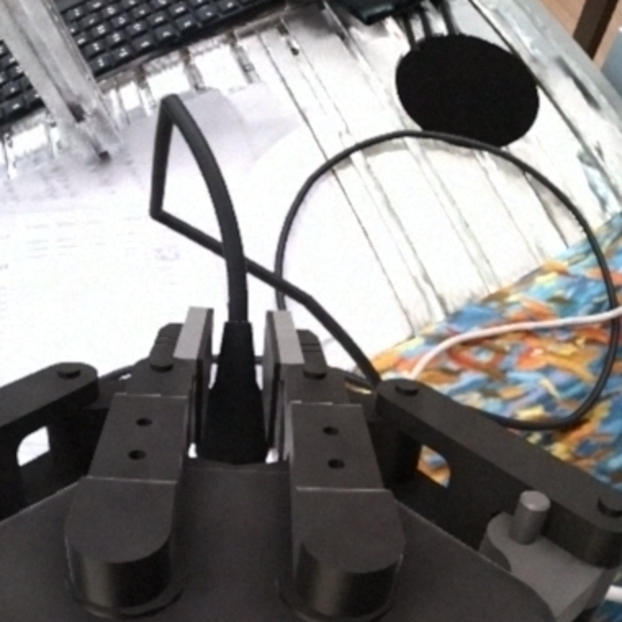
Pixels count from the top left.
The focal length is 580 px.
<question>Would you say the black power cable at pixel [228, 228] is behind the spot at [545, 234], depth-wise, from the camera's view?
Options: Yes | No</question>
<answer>No</answer>
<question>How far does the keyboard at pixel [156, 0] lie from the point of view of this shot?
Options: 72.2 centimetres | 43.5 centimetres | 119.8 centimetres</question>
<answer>43.5 centimetres</answer>
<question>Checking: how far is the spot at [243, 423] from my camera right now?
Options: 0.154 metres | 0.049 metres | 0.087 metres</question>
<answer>0.154 metres</answer>
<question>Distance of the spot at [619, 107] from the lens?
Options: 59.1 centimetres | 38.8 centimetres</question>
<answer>38.8 centimetres</answer>
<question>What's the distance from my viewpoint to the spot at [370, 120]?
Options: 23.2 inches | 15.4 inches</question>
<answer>15.4 inches</answer>
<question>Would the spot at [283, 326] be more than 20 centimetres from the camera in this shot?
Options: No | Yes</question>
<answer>No</answer>
